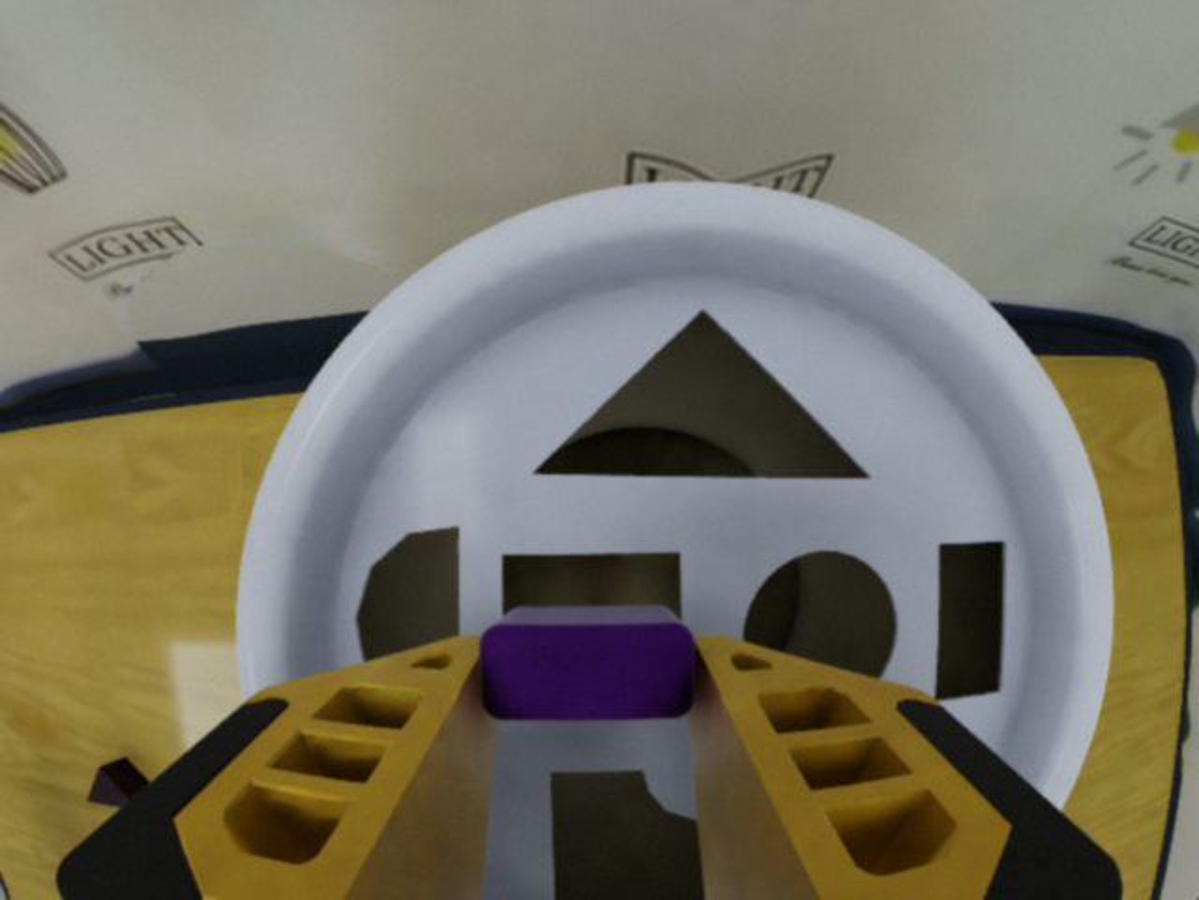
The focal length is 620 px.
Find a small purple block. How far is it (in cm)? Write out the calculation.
Position in the image: (518, 659)
Edges: (479, 663), (695, 663)
Apparent size = 695 - 479 = 216 px
Physical size ≈ 2.9 cm
Depth = focal length × physical size / apparent size = 620 × 2.9 / 216 = 8.3 cm
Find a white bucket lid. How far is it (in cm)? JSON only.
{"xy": [606, 300], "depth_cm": 12.4}
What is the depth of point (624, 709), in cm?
7.8
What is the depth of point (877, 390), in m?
0.121
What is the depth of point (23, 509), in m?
0.323
